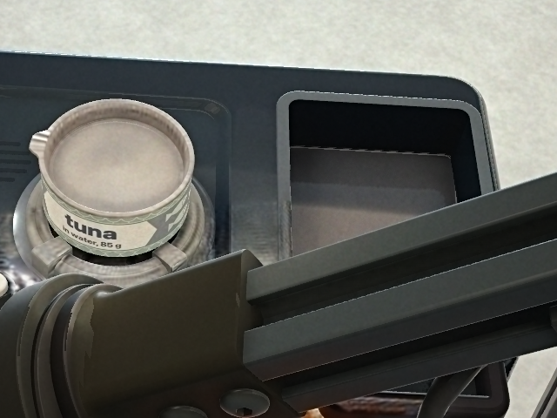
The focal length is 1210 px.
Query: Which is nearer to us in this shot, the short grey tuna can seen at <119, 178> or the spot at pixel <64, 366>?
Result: The spot at pixel <64, 366>
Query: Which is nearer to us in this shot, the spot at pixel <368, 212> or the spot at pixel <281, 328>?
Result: The spot at pixel <281, 328>
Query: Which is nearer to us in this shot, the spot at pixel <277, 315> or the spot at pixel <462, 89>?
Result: The spot at pixel <277, 315>
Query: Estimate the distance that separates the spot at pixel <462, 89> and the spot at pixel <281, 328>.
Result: Approximately 17.0 in
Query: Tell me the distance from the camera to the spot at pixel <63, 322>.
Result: Approximately 8.8 in
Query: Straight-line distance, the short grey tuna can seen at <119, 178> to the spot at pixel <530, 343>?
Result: Approximately 13.5 in
